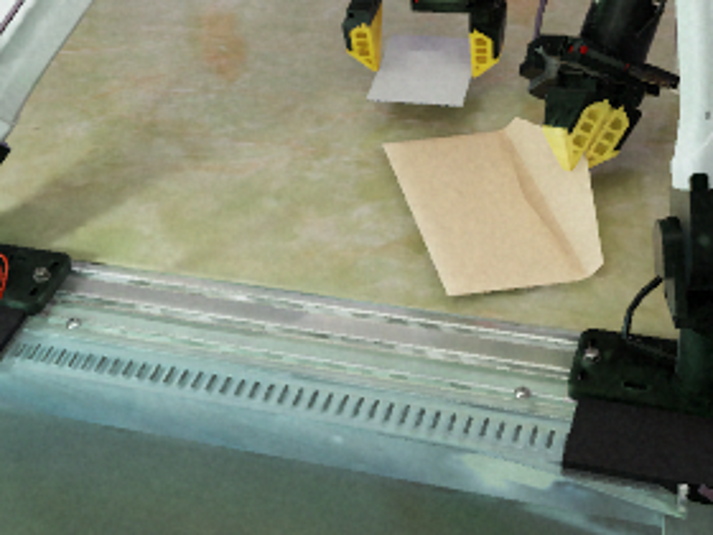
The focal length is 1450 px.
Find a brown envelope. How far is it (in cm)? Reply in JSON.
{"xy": [495, 240], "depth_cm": 113.6}
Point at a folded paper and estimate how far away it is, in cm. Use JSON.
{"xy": [403, 67], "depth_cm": 132.0}
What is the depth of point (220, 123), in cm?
134.2
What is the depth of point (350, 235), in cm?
117.9
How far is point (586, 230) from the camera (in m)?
1.12
